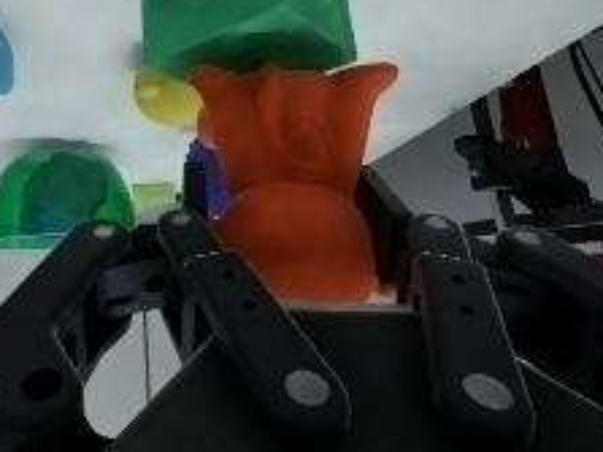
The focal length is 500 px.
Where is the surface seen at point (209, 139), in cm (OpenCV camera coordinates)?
(-3.5, -3.2, 17.2)

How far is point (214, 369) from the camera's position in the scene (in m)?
0.09

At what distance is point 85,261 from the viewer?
0.326 ft

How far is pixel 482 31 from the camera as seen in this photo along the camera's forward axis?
29.7cm

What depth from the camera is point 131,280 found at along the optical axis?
4.48 inches

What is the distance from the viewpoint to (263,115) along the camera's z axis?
147mm

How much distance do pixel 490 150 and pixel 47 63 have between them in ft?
1.13

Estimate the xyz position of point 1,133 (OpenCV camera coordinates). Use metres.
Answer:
(-0.243, -0.073, 0.348)

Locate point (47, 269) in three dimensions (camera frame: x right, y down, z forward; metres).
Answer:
(-0.053, 0.009, 0.095)

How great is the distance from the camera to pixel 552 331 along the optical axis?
13.9cm

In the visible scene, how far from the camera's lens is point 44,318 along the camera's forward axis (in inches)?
3.31

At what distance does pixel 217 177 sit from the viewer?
1.133ft

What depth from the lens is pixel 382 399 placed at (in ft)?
0.28
